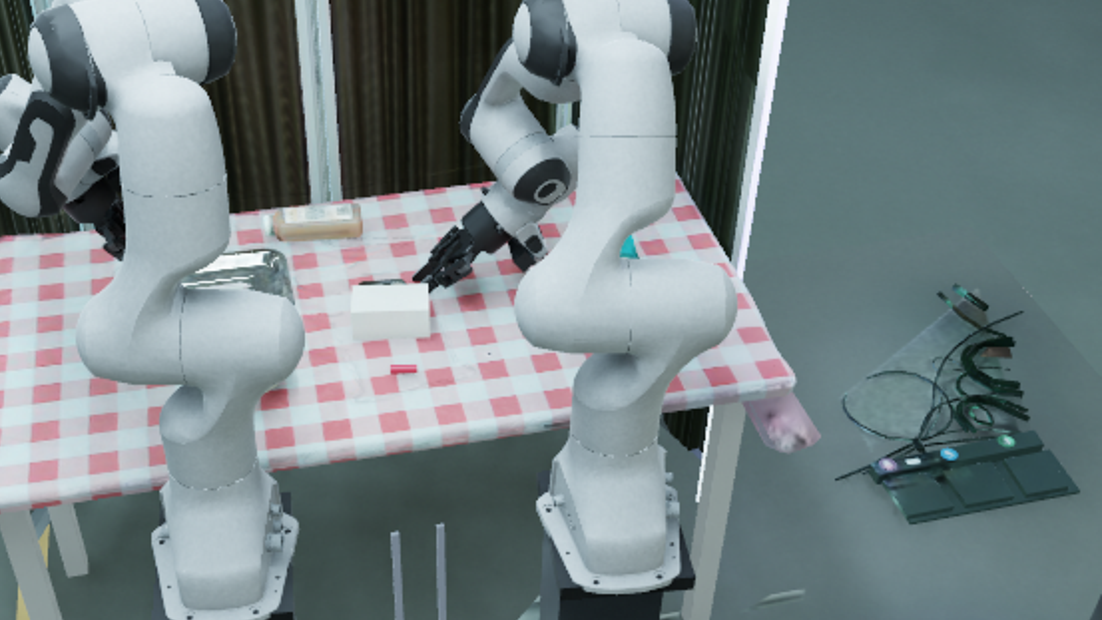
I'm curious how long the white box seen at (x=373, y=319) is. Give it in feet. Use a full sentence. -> The longest measurement of the white box seen at (x=373, y=319) is around 0.4 feet.
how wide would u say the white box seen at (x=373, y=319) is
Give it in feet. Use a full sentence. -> The white box seen at (x=373, y=319) has a width of 0.3 feet.
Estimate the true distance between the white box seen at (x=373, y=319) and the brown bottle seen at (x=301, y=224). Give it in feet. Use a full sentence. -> The estimated distance from the brown bottle seen at (x=301, y=224) to the white box seen at (x=373, y=319) is 0.9 feet.
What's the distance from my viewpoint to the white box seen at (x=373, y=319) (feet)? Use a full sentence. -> The white box seen at (x=373, y=319) has a depth from the camera of 6.9 feet.
